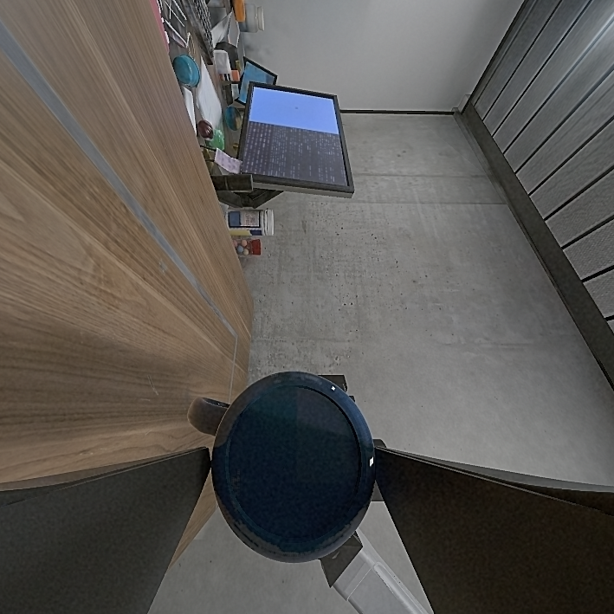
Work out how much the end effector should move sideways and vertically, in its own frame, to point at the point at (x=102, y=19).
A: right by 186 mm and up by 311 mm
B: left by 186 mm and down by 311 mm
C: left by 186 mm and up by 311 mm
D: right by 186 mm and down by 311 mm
C: left by 186 mm and up by 311 mm
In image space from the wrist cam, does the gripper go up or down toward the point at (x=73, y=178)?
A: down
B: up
B: up
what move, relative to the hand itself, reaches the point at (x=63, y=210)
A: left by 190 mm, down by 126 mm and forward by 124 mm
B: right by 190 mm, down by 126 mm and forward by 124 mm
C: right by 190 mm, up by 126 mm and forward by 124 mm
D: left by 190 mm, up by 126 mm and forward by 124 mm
D: left by 190 mm, up by 126 mm and forward by 124 mm
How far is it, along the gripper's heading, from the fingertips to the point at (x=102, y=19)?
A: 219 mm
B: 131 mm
A: 219 mm
